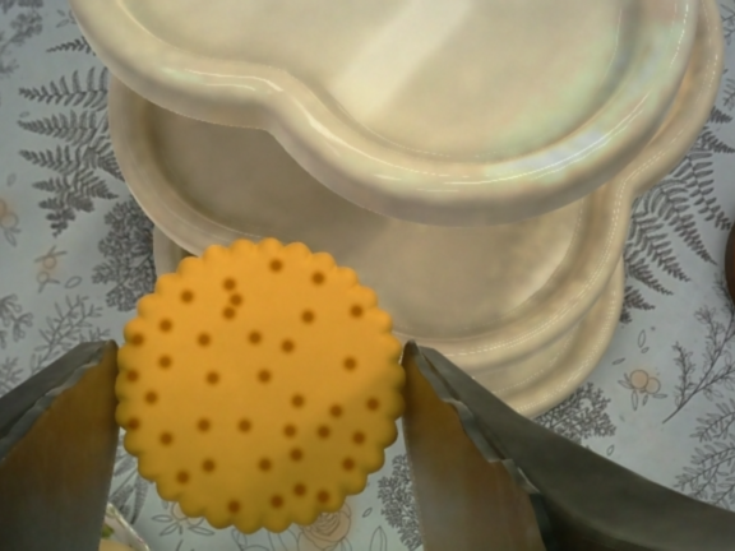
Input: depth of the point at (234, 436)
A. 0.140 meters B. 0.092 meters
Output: A. 0.140 meters
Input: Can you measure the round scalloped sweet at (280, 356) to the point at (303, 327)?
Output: 0.006 meters
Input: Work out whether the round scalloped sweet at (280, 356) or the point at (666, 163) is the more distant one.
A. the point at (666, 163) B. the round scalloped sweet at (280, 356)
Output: A. the point at (666, 163)
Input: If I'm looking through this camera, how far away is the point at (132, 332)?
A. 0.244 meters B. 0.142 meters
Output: B. 0.142 meters
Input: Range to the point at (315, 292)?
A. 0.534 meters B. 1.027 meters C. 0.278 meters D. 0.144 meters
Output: D. 0.144 meters
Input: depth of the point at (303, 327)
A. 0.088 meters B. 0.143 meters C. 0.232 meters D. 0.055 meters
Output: B. 0.143 meters
